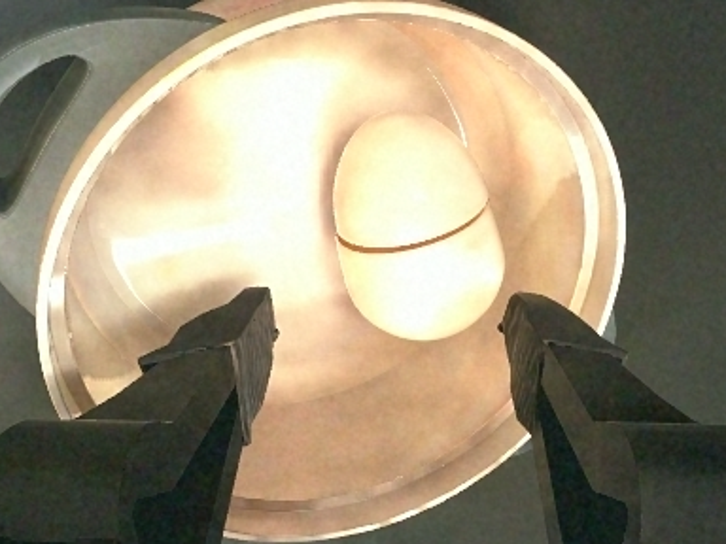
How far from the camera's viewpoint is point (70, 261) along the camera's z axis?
198mm

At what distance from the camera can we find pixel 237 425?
16.7cm

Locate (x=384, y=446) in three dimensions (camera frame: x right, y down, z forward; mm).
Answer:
(5, 42, 215)

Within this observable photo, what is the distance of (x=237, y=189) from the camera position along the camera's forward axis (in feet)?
0.692

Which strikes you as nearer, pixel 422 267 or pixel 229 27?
pixel 229 27

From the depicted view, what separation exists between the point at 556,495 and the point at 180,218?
0.354 feet

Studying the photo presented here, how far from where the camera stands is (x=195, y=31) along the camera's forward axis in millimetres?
146

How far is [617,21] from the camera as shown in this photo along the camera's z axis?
0.741ft

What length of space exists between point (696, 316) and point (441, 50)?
13.6 cm

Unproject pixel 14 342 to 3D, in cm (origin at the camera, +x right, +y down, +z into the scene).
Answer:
(-8.3, 1.7, 21.5)

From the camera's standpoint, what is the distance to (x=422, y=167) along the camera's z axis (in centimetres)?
18.9

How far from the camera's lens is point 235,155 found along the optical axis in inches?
8.15

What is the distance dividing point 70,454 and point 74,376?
2.14 inches

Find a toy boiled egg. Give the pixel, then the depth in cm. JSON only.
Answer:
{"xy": [454, 286], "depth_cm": 19.6}

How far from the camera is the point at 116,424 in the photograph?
12.1 cm

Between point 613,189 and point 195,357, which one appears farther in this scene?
point 613,189

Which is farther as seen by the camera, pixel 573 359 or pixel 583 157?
pixel 583 157

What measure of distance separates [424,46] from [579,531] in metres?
0.115
